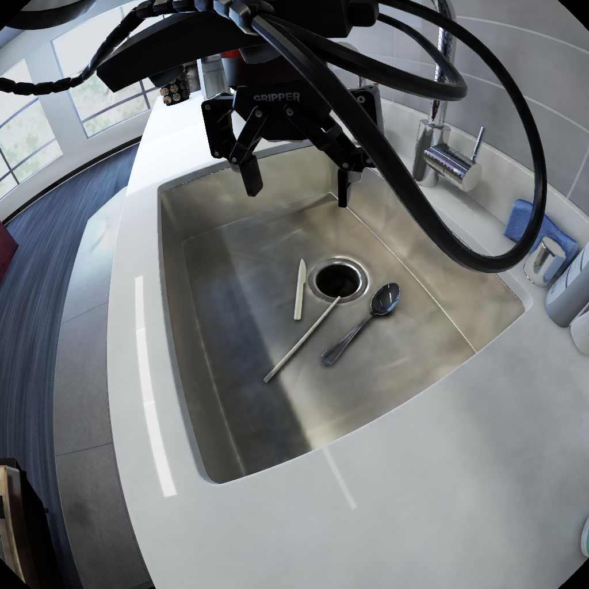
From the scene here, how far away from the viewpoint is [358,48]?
1.439ft

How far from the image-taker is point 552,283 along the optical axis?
0.258 metres

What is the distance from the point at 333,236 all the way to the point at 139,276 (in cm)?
41.5

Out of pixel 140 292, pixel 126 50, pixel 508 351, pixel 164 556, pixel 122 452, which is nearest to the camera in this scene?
pixel 126 50

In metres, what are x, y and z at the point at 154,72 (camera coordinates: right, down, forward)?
(-0.067, -0.106, 0.087)

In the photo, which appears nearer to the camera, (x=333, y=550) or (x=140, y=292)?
(x=333, y=550)

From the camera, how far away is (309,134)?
0.170 meters

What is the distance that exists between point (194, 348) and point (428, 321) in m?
0.394

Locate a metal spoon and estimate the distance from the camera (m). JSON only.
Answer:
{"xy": [387, 293], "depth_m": 0.469}

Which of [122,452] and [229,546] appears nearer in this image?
[229,546]

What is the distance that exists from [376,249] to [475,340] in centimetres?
27.8

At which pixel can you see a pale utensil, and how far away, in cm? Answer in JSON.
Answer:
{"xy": [301, 273], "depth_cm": 53.2}

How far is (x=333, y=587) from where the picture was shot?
0.381 feet

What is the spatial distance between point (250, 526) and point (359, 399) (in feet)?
0.841

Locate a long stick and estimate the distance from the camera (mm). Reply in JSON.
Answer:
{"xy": [294, 350], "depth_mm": 429}

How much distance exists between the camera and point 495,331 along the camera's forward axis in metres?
0.334

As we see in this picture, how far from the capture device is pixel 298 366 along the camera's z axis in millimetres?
419

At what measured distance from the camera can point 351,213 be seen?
2.110ft

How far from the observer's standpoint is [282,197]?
0.669m

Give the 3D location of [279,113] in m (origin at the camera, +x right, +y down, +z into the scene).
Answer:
(-0.011, -0.134, 0.170)
